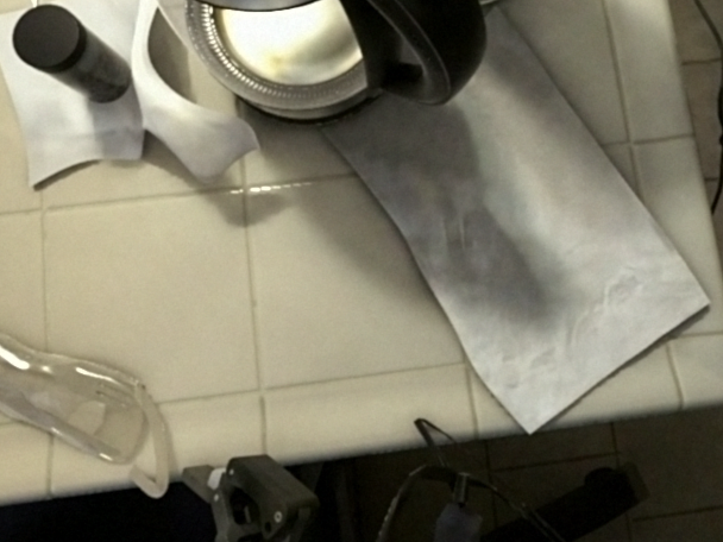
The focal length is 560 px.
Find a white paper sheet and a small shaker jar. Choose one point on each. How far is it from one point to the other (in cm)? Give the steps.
White paper sheet: pixel (534, 218), depth ≈ 43.4 cm
Small shaker jar: pixel (93, 77), depth ≈ 39.9 cm
Difference across the image ≈ 33.7 cm
Depth difference = 43.4 − 39.9 = 3.5 cm
Straight-line distance = √(difference across the image² + depth difference²) = √(33.7² + 3.5²) = 33.9 cm
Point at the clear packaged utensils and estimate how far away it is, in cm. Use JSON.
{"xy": [94, 399], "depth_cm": 39.6}
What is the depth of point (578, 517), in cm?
116.7
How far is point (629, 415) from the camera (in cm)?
41.8
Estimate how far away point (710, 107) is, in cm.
143.4
